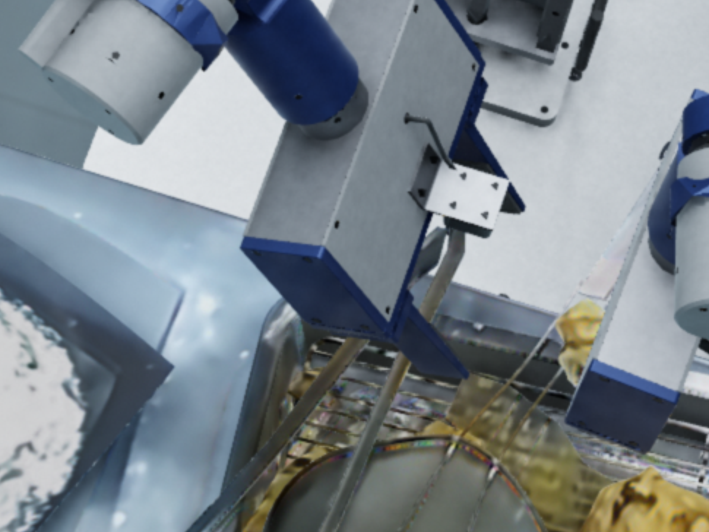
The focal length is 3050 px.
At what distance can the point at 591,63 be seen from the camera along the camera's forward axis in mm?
2465

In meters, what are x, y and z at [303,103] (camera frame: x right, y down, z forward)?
(-0.023, -0.073, 1.368)

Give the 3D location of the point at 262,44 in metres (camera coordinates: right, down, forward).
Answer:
(-0.040, -0.097, 1.328)

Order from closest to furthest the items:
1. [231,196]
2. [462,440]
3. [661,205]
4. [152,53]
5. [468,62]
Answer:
[152,53] < [661,205] < [468,62] < [462,440] < [231,196]

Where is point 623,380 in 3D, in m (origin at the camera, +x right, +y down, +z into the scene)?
(0.123, 0.053, 1.395)

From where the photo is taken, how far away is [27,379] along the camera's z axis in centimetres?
176.1

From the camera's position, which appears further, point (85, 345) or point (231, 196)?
point (231, 196)

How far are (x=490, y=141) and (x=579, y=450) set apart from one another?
673mm

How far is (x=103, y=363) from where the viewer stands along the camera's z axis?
1.772 metres

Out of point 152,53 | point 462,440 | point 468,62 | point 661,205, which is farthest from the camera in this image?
point 462,440

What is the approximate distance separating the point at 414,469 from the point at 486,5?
2.426 ft

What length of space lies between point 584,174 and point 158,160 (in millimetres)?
339

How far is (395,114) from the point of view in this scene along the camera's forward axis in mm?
1418

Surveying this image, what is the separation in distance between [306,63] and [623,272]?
196 millimetres

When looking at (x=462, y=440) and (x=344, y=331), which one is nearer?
(x=344, y=331)

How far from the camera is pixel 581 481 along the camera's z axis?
1.755 meters

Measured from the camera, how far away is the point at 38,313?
178.6 centimetres

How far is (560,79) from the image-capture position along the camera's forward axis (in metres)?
2.441

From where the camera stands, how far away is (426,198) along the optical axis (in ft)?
4.754

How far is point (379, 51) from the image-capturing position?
141.5 centimetres

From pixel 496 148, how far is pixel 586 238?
104mm

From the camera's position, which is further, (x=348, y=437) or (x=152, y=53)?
(x=348, y=437)

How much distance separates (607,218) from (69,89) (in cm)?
117.9
